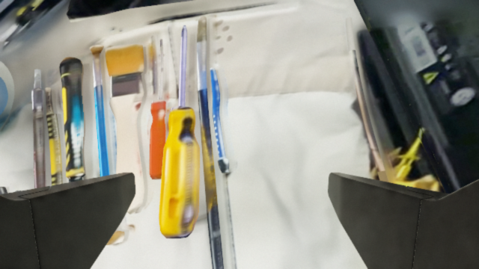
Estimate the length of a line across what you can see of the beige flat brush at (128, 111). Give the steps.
Actual span ≈ 14.5 cm
Edges: (123, 44), (137, 209)
Span in the image = √((137 − 123)² + (209 − 44)²) = 166 px
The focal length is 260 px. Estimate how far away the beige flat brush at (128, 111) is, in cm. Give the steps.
Distance from the camera = focal length × actual span / span in the image = 260 × 14.5 / 166 = 22.7 cm
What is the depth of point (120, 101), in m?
0.22
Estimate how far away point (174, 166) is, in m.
0.18
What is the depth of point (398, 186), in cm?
7.9
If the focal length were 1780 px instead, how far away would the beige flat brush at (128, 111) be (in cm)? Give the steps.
Distance from the camera = focal length × actual span / span in the image = 1780 × 14.5 / 166 = 155.5 cm
